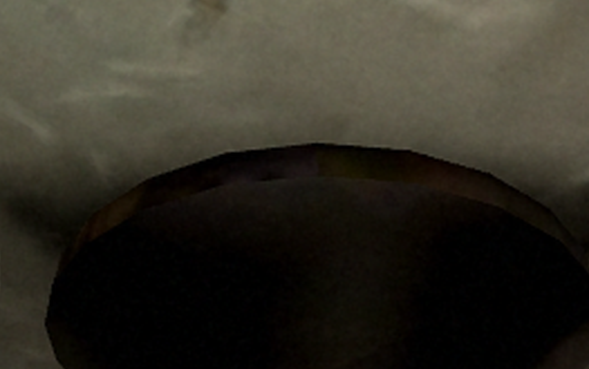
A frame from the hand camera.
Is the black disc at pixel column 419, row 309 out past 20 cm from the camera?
Nope.
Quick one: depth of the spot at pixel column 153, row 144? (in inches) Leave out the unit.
3.3
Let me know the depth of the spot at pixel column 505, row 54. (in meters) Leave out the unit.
0.073
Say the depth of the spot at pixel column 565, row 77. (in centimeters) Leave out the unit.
7.5
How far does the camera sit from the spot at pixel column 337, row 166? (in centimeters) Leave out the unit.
8.1
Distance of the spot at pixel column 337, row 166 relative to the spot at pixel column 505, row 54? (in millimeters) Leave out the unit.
23
